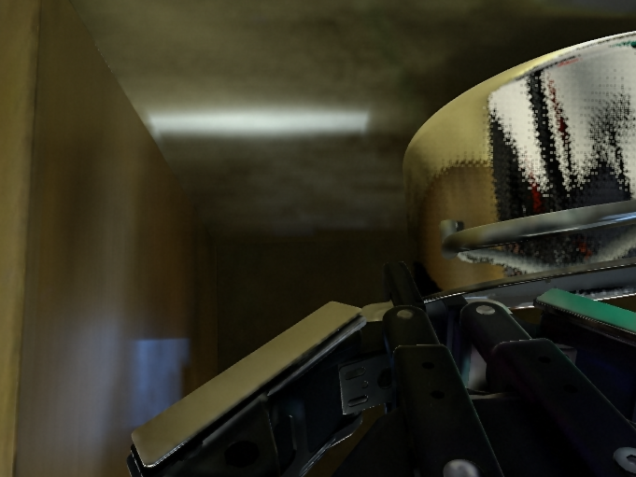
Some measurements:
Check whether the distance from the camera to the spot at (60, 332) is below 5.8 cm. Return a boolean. False
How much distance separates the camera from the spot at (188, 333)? 30 cm.
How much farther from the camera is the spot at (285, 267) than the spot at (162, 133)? 27 cm.
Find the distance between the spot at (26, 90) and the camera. 11 cm.
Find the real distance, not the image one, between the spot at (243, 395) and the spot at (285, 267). 40 cm.
